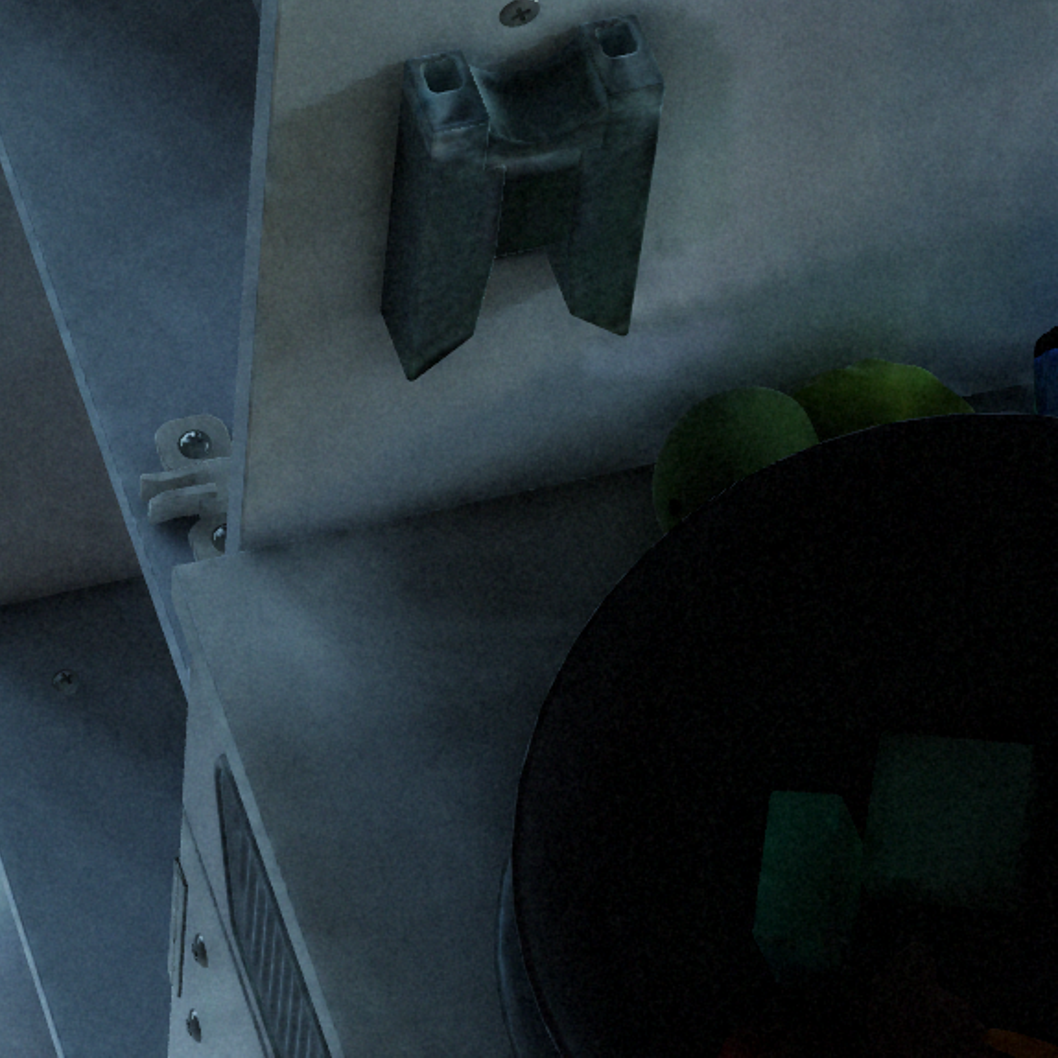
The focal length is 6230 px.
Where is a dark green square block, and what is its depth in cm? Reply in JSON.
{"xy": [933, 815], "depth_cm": 119.6}
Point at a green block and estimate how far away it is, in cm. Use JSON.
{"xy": [813, 937], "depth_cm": 117.6}
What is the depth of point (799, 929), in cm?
117.7
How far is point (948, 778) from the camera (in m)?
1.198
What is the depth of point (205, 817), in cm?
128.2
